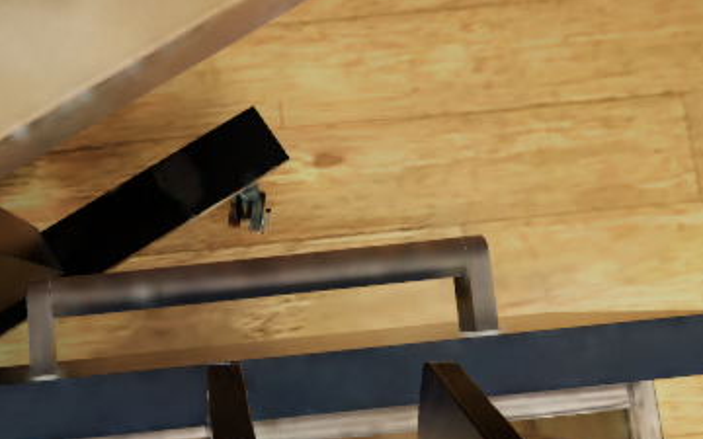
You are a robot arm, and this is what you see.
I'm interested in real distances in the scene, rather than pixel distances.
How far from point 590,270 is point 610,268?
The distance is about 2.4 centimeters.
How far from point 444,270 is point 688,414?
The distance is about 85.3 centimeters.
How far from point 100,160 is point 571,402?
The distance is about 76.8 centimeters.
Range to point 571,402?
About 30.5 centimeters from the camera.
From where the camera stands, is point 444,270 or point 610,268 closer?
Point 444,270 is in front.
